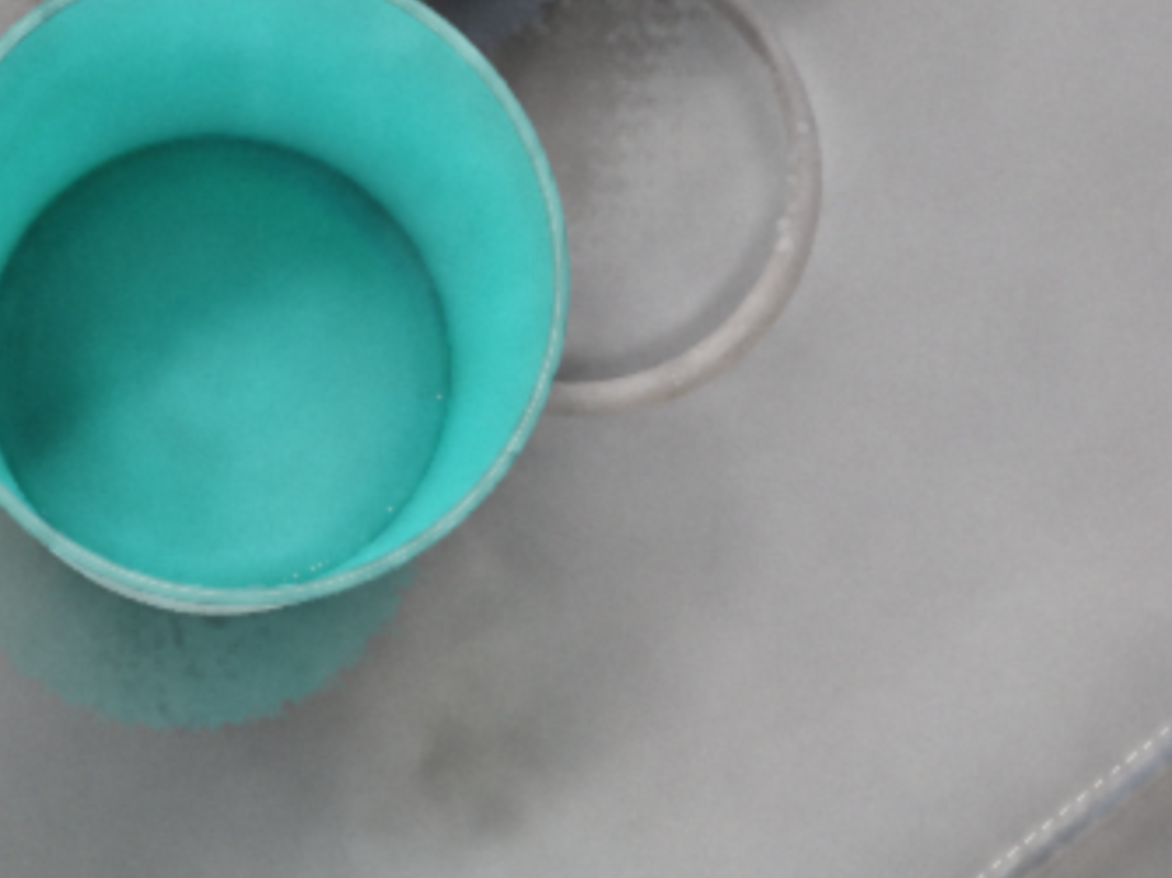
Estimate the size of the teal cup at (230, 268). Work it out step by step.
Physical size ≈ 5.0 cm
Opposite edges: (0, 38), (471, 510)
Apparent size = √((471 - 0)² + (510 - 38)²) = 667 px
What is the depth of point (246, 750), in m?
0.466
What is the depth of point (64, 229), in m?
0.470
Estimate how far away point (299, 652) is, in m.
0.468
